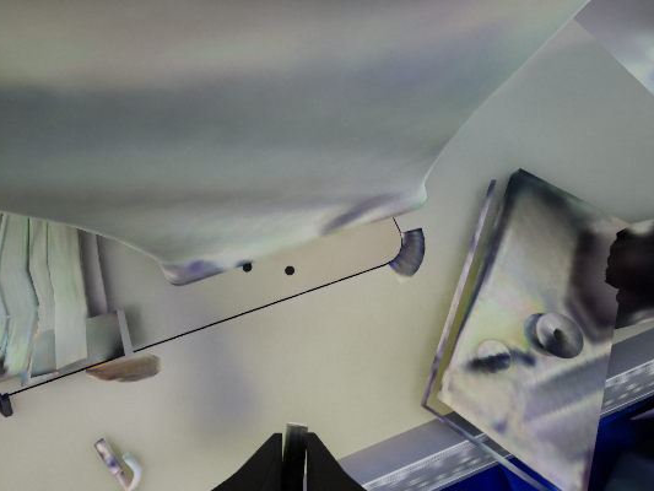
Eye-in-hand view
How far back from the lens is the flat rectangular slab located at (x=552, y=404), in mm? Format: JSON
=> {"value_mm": 126}
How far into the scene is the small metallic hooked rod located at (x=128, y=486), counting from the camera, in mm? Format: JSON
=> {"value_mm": 99}
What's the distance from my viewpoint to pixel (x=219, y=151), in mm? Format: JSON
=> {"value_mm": 63}
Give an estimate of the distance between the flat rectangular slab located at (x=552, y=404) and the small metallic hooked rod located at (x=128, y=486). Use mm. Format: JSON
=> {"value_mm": 196}
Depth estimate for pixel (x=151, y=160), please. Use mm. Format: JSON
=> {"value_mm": 56}
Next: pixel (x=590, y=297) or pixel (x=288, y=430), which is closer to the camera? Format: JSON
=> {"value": "pixel (x=288, y=430)"}
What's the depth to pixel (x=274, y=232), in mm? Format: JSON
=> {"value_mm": 133}
